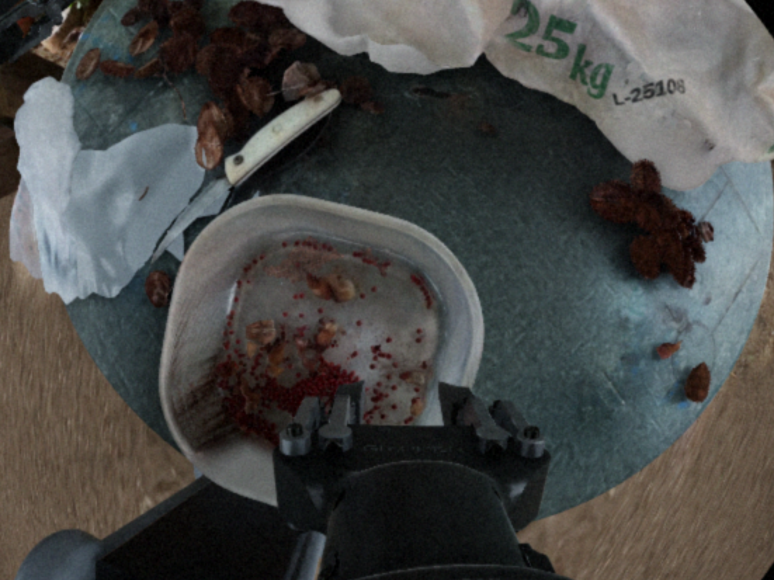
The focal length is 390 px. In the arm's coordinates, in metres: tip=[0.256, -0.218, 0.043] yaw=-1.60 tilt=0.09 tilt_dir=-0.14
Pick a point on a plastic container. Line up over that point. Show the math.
Plastic container: pixel (394, 273)
Spot straight below the gripper: (396, 361)
Offset right in the image ≈ -0.004 m
Offset up in the image ≈ 0.072 m
Image right, in the arm's axes = (cos(yaw), sin(yaw)) = (cos(-1.60), sin(-1.60)) = (-0.029, -1.000)
Image up, in the arm's axes = (-sin(yaw), cos(yaw)) = (1.000, -0.029)
Move = offset right × image right + offset up × image up = -0.004 × (-0.029, -1.000) + 0.072 × (1.000, -0.029) = (0.072, 0.002) m
Goal = tip + move = (0.256, -0.218) + (0.072, 0.002) = (0.328, -0.216) m
Length of the move = √(0.072² + 0.002²) = 0.072 m
Lined up already (within 0.02 m)? 0.072 ≥ 0.02, so no
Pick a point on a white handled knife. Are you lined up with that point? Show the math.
White handled knife: pixel (301, 120)
Spot straight below the gripper: (396, 361)
Offset right in the image ≈ -0.084 m
Offset up in the image ≈ 0.203 m
Image right, in the arm's axes = (cos(yaw), sin(yaw)) = (cos(-1.60), sin(-1.60)) = (-0.029, -1.000)
Image up, in the arm's axes = (-sin(yaw), cos(yaw)) = (1.000, -0.029)
Move = offset right × image right + offset up × image up = -0.084 × (-0.029, -1.000) + 0.203 × (1.000, -0.029) = (0.205, 0.078) m
Goal = tip + move = (0.256, -0.218) + (0.205, 0.078) = (0.461, -0.140) m
Length of the move = √(0.205² + 0.078²) = 0.219 m
Lined up (within 0.02 m)? 0.219 ≥ 0.02, so no
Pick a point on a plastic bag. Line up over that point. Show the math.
Plastic bag: pixel (61, 200)
Spot straight below the gripper: (396, 361)
Offset right in the image ≈ -0.296 m
Offset up in the image ≈ 0.139 m
Image right, in the arm's axes = (cos(yaw), sin(yaw)) = (cos(-1.60), sin(-1.60)) = (-0.029, -1.000)
Image up, in the arm's axes = (-sin(yaw), cos(yaw)) = (1.000, -0.029)
Move = offset right × image right + offset up × image up = -0.296 × (-0.029, -1.000) + 0.139 × (1.000, -0.029) = (0.148, 0.292) m
Goal = tip + move = (0.256, -0.218) + (0.148, 0.292) = (0.404, 0.074) m
Length of the move = √(0.148² + 0.292²) = 0.327 m
Lined up already (within 0.02 m)? 0.327 ≥ 0.02, so no
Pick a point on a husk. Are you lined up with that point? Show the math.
Husk: pixel (261, 89)
Spot straight below the gripper: (396, 361)
Offset right in the image ≈ -0.126 m
Offset up in the image ≈ 0.242 m
Image right, in the arm's axes = (cos(yaw), sin(yaw)) = (cos(-1.60), sin(-1.60)) = (-0.029, -1.000)
Image up, in the arm's axes = (-sin(yaw), cos(yaw)) = (1.000, -0.029)
Move = offset right × image right + offset up × image up = -0.126 × (-0.029, -1.000) + 0.242 × (1.000, -0.029) = (0.246, 0.119) m
Goal = tip + move = (0.256, -0.218) + (0.246, 0.119) = (0.502, -0.099) m
Length of the move = √(0.246² + 0.119²) = 0.273 m
Lined up (within 0.02 m)? 0.273 ≥ 0.02, so no
